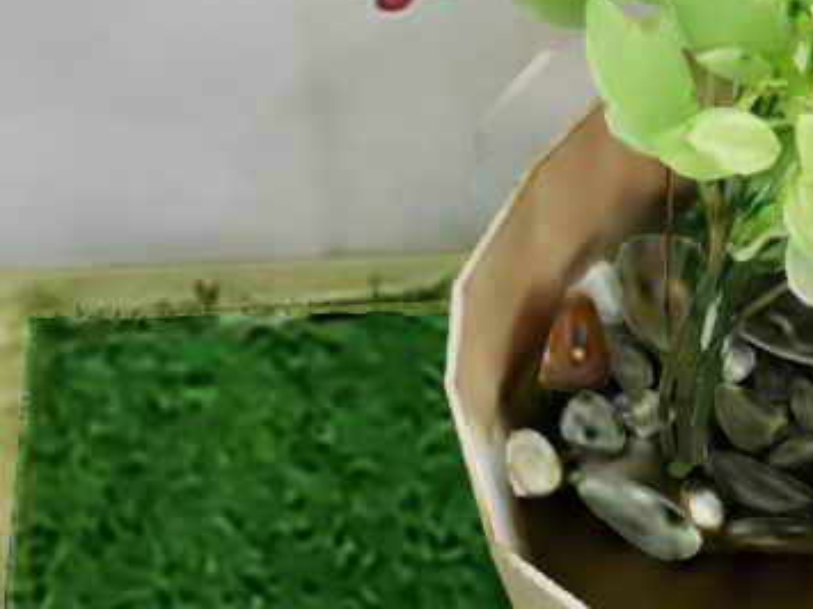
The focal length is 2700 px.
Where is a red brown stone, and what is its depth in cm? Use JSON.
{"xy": [589, 358], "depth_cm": 77.5}
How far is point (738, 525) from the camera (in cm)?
76.6
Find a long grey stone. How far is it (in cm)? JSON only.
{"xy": [651, 511], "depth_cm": 75.8}
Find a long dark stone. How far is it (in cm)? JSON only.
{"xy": [727, 465], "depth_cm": 77.0}
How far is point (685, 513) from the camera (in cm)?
76.4
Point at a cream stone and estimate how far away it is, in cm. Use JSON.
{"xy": [530, 452], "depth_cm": 76.4}
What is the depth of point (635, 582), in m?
0.761
